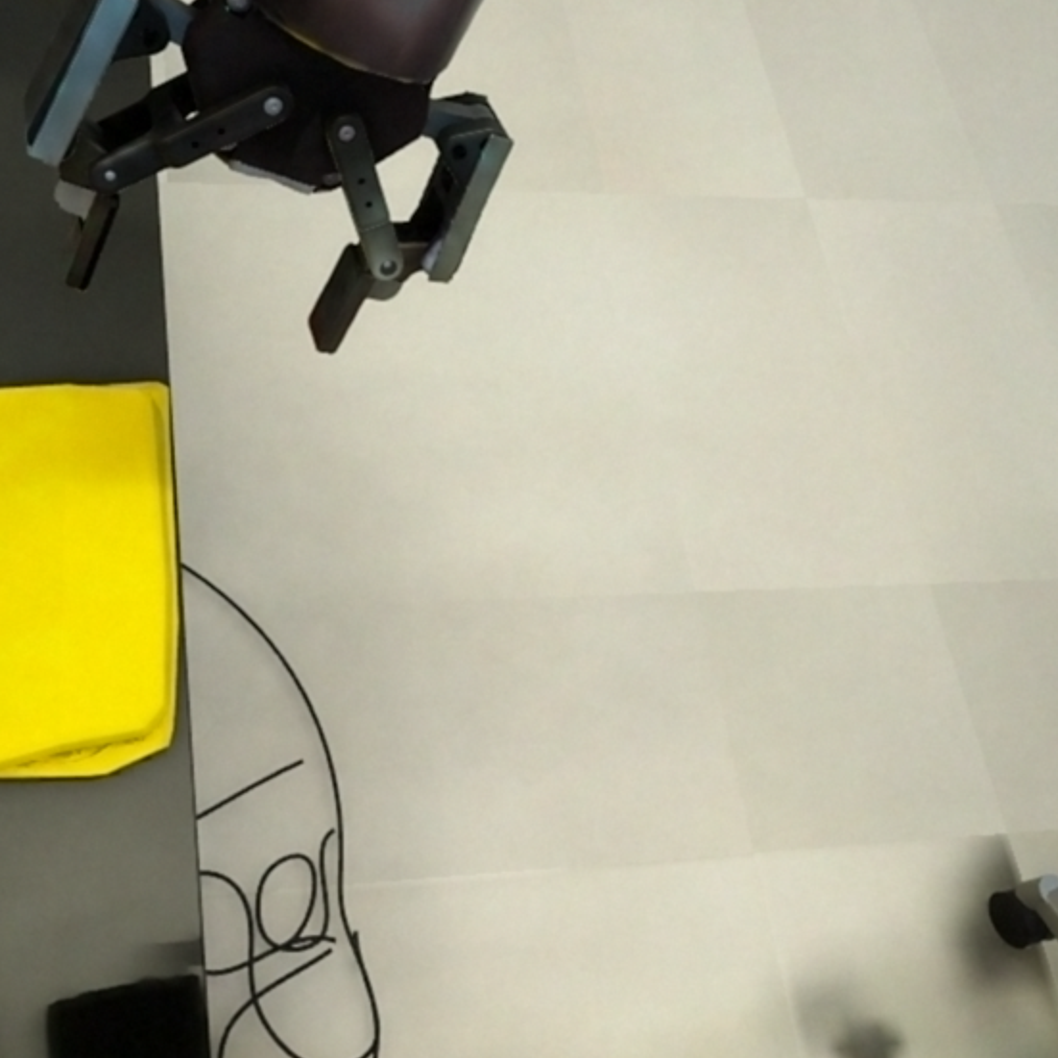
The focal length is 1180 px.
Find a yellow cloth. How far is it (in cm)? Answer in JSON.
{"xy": [48, 577], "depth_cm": 49.9}
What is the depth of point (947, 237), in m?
1.702
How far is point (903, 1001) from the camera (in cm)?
120.7
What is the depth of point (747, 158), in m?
1.714
